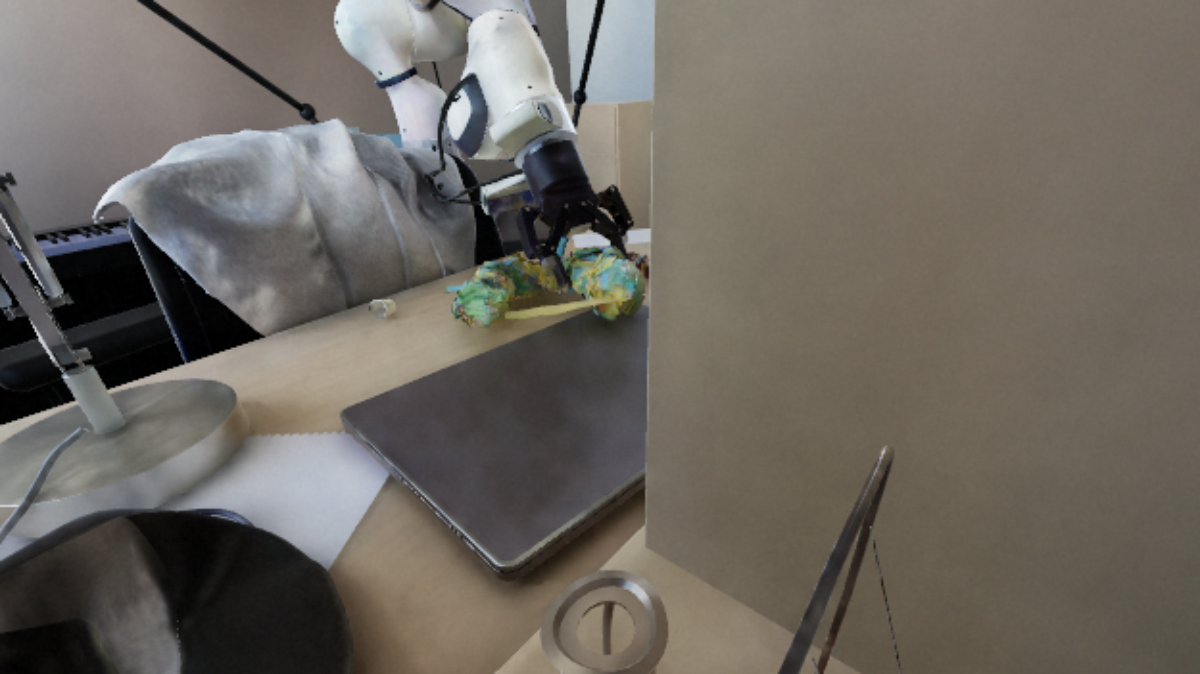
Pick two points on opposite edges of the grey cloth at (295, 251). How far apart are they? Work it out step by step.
Physical size ~ 25.3 cm
Edges: (255, 130), (318, 318)
Size in pixels = sqrt((318 - 255)**2 + (318 - 130)**2) = 198 px
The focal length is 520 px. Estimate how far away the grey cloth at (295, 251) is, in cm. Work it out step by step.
Distance from the camera = focal length * physical size / size in pixels = 520 * 25.3 / 198 = 66.4 cm
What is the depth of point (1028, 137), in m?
0.124
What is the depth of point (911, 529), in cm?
18.5
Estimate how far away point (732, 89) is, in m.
0.163
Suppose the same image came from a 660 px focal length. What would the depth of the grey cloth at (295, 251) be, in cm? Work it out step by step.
Distance from the camera = focal length * physical size / size in pixels = 660 * 25.3 / 198 = 84.3 cm
